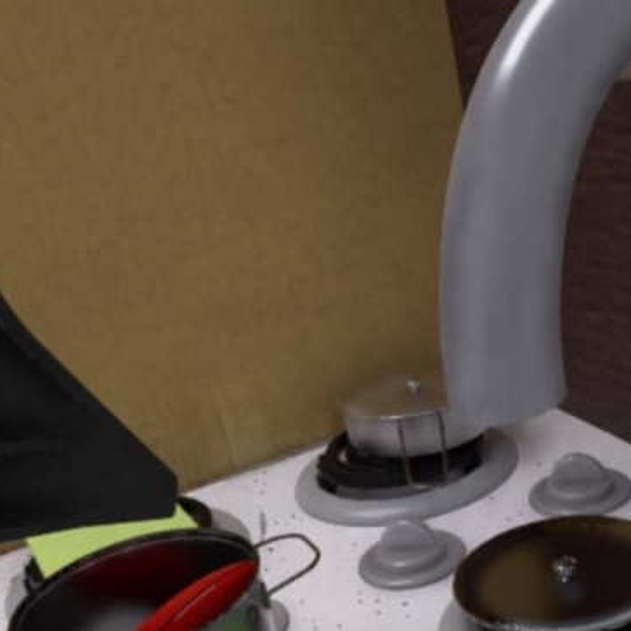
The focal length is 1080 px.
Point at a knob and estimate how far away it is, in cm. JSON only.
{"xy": [408, 552], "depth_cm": 51.6}
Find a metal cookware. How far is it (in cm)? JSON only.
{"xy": [413, 380], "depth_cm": 61.0}
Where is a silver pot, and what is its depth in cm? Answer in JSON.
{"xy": [409, 442], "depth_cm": 58.0}
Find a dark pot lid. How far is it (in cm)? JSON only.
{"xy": [621, 572], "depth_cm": 43.5}
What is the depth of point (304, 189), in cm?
64.2
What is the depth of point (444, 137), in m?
0.668
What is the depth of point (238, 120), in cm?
61.8
